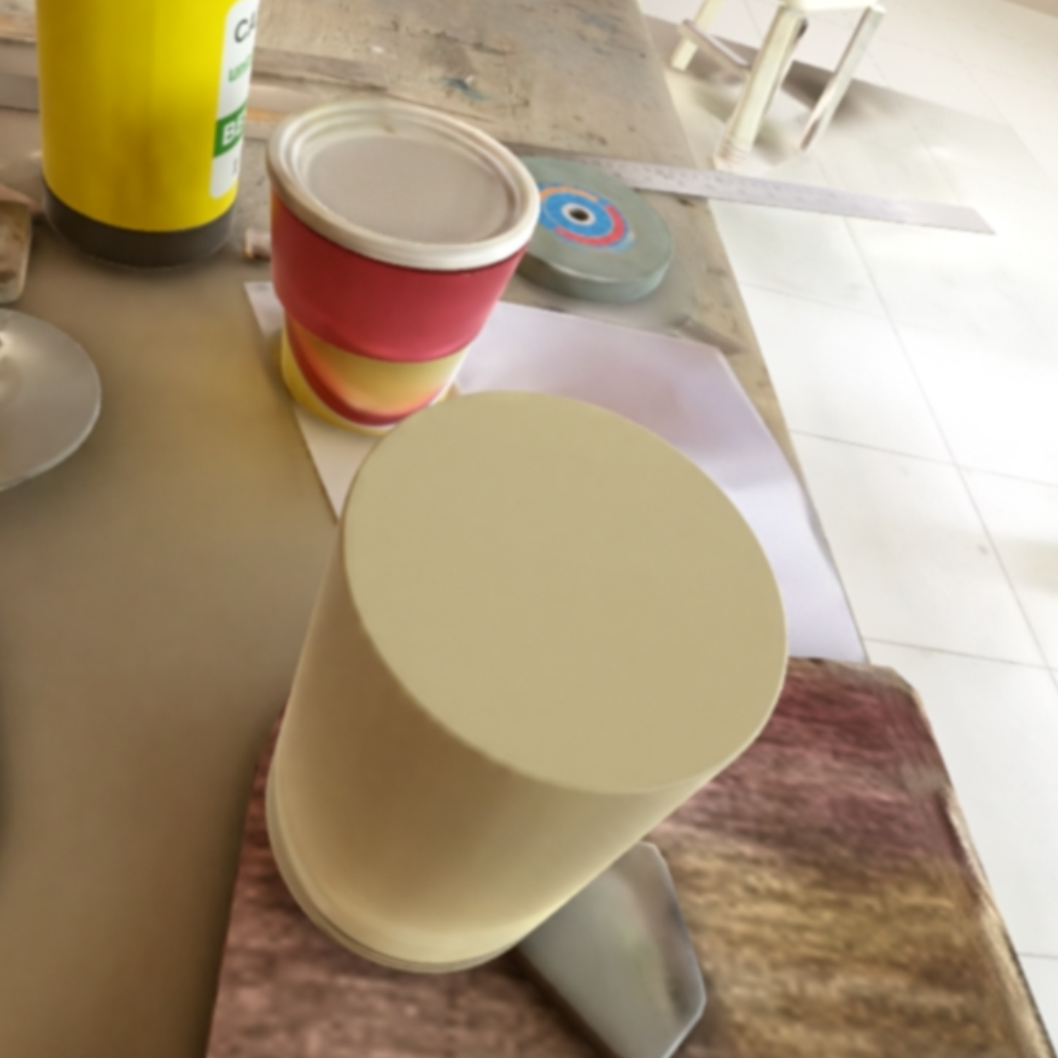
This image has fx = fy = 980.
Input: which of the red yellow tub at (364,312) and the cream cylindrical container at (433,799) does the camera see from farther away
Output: The red yellow tub
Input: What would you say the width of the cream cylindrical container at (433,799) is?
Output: 0.092 meters
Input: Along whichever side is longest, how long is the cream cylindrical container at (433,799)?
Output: 0.154 meters
